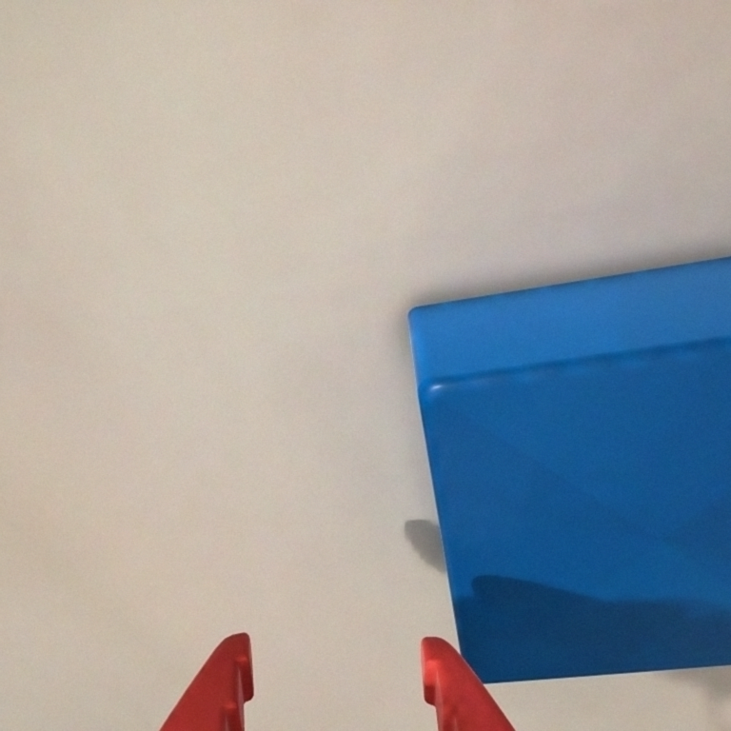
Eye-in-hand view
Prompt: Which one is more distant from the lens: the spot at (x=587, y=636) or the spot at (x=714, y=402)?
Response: I think the spot at (x=587, y=636).

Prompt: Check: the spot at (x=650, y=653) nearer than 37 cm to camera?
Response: yes

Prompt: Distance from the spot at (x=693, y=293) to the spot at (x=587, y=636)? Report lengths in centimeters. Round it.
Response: 10 cm

